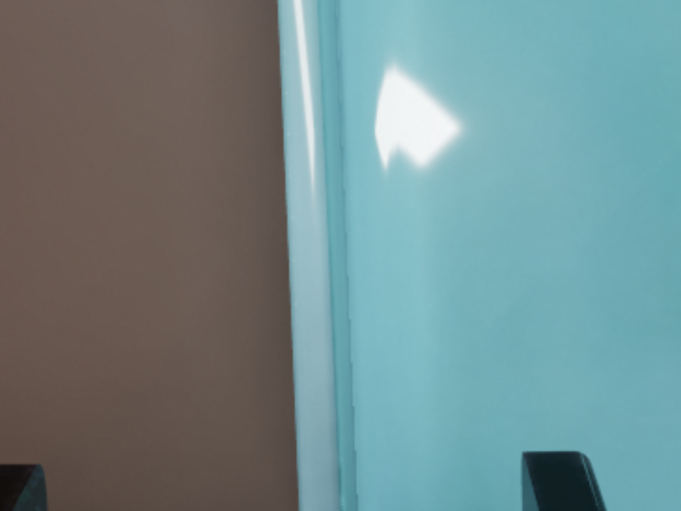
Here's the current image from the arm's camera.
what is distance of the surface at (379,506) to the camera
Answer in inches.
9.1 inches
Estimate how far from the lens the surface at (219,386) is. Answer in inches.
9.2 inches
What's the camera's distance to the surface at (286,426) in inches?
9.2 inches
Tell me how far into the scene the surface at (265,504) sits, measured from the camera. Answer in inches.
9.2 inches
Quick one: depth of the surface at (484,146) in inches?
9.2 inches
